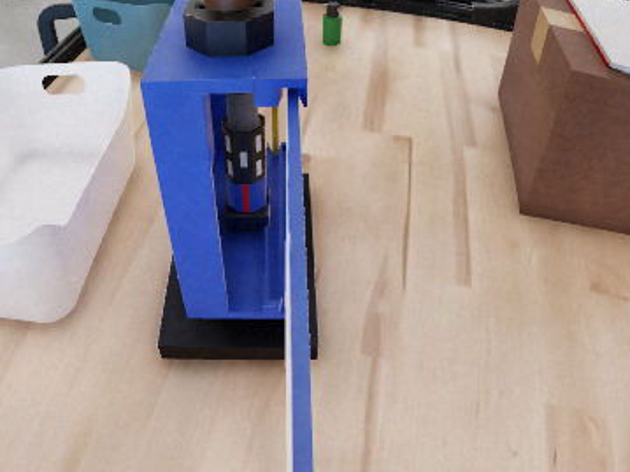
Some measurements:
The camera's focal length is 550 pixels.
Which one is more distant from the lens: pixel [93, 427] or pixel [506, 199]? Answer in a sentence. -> Between pixel [93, 427] and pixel [506, 199], the one lying at greater depth is pixel [506, 199].
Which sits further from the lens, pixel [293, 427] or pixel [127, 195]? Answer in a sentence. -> Between pixel [127, 195] and pixel [293, 427], the more distant from the lens is pixel [127, 195].
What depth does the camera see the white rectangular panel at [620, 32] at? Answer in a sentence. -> Seen from the camera, the white rectangular panel at [620, 32] lies at a depth of 35.0 cm.
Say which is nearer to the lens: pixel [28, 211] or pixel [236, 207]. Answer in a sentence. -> Between pixel [28, 211] and pixel [236, 207], the one more in the foreground is pixel [236, 207].
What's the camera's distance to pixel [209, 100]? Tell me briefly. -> The distance between the lens and pixel [209, 100] is 34.0 cm.
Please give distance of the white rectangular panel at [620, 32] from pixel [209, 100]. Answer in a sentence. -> The 3D distance between the white rectangular panel at [620, 32] and pixel [209, 100] comes to 30.3 cm.
